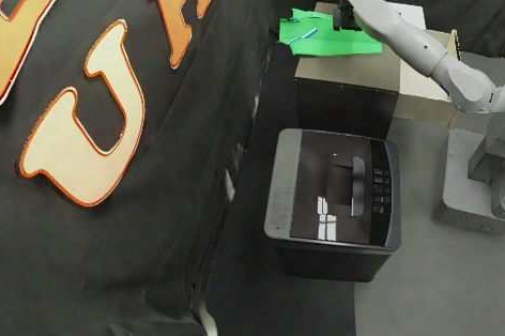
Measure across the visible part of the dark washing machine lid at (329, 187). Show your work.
Actual size ≈ 25.9 cm
Endpoints: (297, 184), (371, 191)
Apparent size = sqrt((371 - 297)^2 + (191 - 184)^2) = 74 px
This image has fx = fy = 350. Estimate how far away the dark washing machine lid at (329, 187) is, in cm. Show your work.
Distance from the camera = focal length * actual size / apparent size = 350 * 25.9 / 74 = 122.5 cm
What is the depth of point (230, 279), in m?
1.710
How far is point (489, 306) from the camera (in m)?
1.525
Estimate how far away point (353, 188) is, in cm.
119.1
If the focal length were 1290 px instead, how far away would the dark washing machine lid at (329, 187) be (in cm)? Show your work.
Distance from the camera = focal length * actual size / apparent size = 1290 * 25.9 / 74 = 451.5 cm
